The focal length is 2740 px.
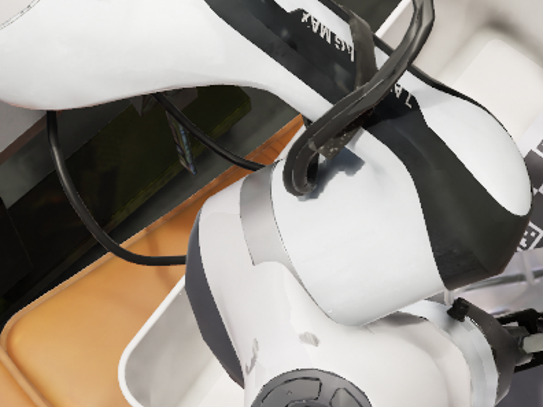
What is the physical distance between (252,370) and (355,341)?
5.5 cm

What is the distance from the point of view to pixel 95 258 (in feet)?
8.282

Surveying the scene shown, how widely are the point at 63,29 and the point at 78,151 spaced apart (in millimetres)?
1231

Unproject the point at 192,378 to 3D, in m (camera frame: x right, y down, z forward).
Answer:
(-0.049, 0.108, 1.693)

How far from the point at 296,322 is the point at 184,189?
3.853 ft

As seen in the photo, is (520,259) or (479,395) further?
(520,259)

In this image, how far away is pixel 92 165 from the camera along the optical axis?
97.02 inches

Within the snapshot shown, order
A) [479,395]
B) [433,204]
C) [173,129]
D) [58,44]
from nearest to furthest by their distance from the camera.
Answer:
[58,44] → [433,204] → [479,395] → [173,129]

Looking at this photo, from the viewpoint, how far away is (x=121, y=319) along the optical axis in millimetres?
1738

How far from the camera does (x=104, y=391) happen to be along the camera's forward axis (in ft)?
5.611

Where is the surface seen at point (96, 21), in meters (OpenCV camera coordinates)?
(-0.079, -0.083, 1.246)

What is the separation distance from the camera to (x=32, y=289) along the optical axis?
2.434 meters

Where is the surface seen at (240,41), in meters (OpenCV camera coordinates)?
(-0.014, -0.075, 1.278)

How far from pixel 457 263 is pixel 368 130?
92 mm

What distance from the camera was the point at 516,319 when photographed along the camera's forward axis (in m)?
1.599

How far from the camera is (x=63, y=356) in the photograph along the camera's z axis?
1.720 metres

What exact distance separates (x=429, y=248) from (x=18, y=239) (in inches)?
40.39

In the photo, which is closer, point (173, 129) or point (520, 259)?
point (520, 259)

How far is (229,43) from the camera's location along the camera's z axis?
1.276 m

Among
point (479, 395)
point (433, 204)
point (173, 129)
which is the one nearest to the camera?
point (433, 204)

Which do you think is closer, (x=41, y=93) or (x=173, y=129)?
(x=41, y=93)

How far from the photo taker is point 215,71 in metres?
1.284

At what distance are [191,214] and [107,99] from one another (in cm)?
50.4
